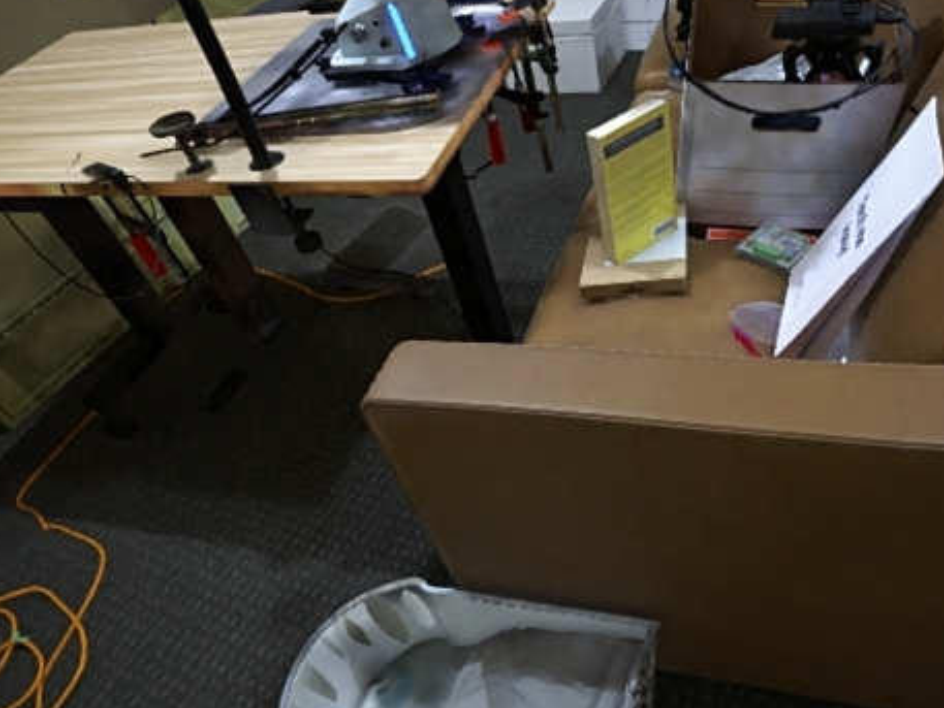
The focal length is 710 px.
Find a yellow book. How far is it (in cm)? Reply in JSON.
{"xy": [645, 143], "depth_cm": 103.6}
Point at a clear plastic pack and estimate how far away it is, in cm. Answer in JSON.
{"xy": [771, 252], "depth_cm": 111.0}
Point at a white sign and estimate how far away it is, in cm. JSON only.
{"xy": [860, 248], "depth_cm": 86.3}
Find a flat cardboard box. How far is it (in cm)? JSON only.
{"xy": [657, 259], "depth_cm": 111.3}
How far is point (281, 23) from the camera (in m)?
1.488
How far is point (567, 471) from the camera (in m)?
0.743
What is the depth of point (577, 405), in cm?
68.1
